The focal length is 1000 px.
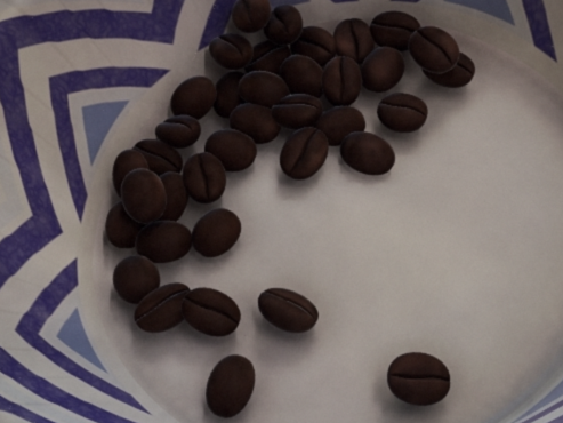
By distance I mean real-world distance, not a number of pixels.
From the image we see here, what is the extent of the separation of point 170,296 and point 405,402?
0.154ft

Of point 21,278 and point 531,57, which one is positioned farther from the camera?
point 531,57

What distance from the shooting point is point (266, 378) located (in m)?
0.178

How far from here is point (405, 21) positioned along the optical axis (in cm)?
20.6

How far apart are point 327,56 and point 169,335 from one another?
66 millimetres

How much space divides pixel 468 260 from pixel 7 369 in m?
0.082

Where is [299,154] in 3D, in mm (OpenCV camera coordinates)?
(4, -11, 194)

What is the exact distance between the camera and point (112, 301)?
19.3cm

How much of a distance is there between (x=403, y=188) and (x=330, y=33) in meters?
0.039

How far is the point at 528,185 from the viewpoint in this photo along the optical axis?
18.8 centimetres

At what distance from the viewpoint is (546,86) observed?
7.75 inches

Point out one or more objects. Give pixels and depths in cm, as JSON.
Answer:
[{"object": "coffee bean", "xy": [228, 141], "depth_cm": 19.9}]

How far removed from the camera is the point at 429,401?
16.4 centimetres

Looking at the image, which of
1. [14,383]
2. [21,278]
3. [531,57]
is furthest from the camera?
[531,57]

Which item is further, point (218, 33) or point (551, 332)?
point (218, 33)

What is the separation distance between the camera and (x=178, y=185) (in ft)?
0.646

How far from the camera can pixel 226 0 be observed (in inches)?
8.32

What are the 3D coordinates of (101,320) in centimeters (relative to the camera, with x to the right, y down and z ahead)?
(-3.4, 2.0, 18.8)
